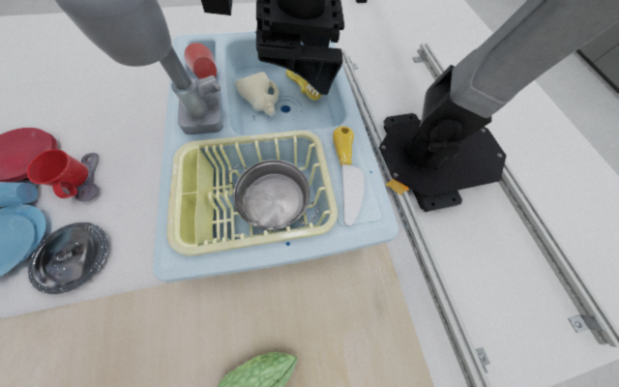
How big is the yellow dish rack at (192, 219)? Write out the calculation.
Physical size ≈ 18.5 cm
Opposite edges: (168, 202), (329, 176)
Apparent size = √((329 − 168)² + (202 − 176)²) = 163 px
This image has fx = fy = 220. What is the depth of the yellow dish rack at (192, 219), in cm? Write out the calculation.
Distance = focal length × physical size / apparent size = 220 × 18.5 / 163 = 25.0 cm
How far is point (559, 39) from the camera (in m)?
0.18
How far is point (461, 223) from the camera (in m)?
0.36
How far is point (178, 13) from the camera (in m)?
0.54
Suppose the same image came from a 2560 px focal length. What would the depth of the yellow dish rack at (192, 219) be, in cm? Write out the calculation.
Distance = focal length × physical size / apparent size = 2560 × 18.5 / 163 = 290.6 cm
